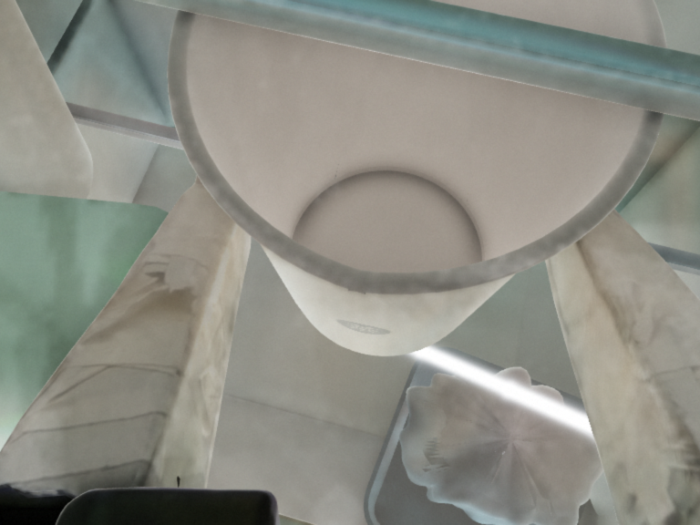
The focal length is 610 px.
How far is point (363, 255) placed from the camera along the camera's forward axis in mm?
161

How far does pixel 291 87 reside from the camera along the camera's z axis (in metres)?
0.127

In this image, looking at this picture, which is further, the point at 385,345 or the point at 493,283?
the point at 385,345

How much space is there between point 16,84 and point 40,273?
4.8 centimetres

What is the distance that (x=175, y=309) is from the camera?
3.55 inches

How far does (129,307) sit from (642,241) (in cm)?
8.5

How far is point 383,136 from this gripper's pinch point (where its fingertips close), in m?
0.028

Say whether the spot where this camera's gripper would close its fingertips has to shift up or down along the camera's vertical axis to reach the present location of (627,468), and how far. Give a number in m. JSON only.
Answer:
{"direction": "down", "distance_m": 0.047}

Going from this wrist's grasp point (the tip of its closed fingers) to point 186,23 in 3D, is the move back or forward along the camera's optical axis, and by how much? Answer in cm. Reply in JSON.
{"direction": "back", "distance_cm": 4.8}

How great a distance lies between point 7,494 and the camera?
0.215 feet

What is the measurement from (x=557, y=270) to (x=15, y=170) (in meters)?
0.139

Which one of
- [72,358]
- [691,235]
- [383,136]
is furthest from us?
[691,235]

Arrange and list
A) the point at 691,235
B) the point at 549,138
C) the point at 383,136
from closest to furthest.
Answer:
the point at 549,138
the point at 383,136
the point at 691,235

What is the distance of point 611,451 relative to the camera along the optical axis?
92 millimetres

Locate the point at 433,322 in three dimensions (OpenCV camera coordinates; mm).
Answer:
(15, 11, 110)

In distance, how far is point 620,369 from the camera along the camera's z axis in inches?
3.43

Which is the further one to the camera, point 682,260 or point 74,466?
point 682,260

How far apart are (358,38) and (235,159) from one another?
36mm

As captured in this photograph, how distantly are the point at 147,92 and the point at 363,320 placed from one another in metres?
0.305

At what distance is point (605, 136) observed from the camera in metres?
0.094

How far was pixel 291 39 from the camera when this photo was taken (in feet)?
0.385

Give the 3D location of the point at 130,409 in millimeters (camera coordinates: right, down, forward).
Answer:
(-27, 18, 74)

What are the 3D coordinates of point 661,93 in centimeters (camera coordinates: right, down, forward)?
(3.9, -2.1, 7.7)

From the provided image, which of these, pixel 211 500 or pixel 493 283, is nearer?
pixel 211 500

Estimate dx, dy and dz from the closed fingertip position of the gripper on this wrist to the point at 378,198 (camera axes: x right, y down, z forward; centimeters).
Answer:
(-0.2, 0.0, 3.3)

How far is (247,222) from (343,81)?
0.072m

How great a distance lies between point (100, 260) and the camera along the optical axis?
138mm
